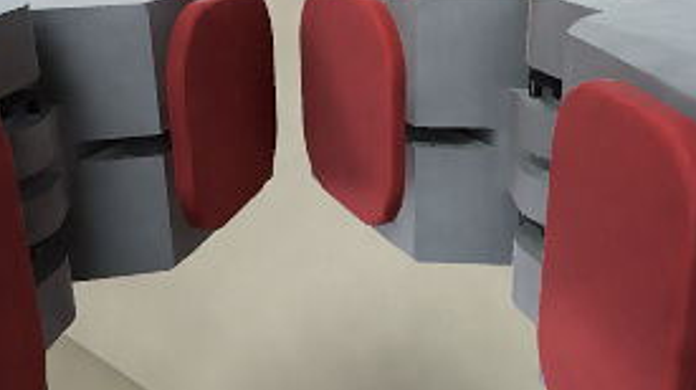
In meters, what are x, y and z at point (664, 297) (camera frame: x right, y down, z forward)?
(0.021, 0.007, 0.057)

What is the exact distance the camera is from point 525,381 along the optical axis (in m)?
0.245

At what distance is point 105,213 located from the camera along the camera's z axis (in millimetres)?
103

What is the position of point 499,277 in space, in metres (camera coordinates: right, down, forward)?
(0.046, 0.025, 0.253)

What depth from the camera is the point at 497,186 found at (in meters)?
0.104

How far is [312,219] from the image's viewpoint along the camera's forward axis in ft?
0.835

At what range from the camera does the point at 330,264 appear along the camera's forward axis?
0.824 ft

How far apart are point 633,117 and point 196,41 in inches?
2.36

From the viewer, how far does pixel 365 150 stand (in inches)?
4.38

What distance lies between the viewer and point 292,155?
26.0 centimetres

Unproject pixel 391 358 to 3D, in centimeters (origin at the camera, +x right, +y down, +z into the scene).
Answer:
(1.2, 4.8, 24.5)

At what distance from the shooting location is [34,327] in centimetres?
7.4

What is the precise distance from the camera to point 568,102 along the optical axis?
0.224 feet
